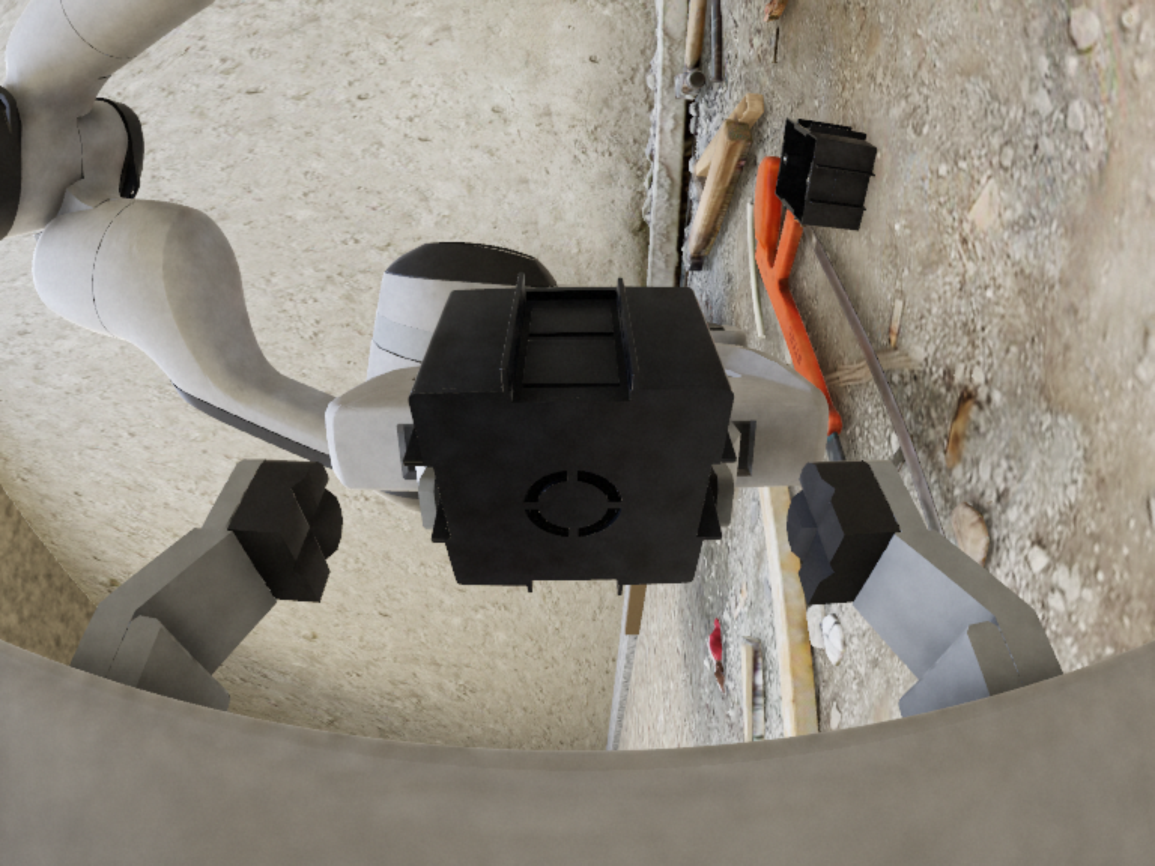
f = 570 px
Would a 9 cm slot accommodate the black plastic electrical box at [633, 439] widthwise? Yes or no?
yes

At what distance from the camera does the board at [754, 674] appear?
about 55.1 cm

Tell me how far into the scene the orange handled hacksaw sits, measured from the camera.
about 49.4 cm

